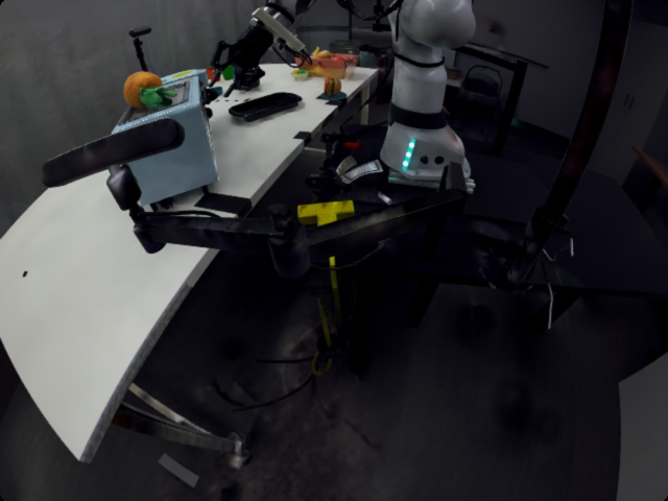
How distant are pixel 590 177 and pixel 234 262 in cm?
167.4

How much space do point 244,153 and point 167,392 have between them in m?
1.00

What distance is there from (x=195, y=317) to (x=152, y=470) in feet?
2.40

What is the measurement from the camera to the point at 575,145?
25.0cm

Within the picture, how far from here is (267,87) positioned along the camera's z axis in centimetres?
110.5

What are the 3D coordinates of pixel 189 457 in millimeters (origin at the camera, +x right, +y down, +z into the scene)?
(-549, 786, 786)

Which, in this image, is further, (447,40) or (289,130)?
(289,130)

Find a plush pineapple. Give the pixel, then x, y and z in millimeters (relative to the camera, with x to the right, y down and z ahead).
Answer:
(150, 86), at (-375, -336, 432)

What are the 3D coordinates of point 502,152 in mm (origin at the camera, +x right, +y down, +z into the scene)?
(560, -324, 798)

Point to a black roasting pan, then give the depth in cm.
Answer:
(258, 105), 92.2 cm

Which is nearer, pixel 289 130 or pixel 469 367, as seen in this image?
pixel 289 130

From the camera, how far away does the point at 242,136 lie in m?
0.75

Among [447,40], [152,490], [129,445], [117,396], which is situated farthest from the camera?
[129,445]

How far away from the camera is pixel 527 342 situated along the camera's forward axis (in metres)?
1.09

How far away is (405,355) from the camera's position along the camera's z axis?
109.9cm

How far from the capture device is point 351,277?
1.740ft

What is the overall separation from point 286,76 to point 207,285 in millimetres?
1118

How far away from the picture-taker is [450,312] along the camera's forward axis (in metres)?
1.23

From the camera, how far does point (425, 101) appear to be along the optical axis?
0.49m
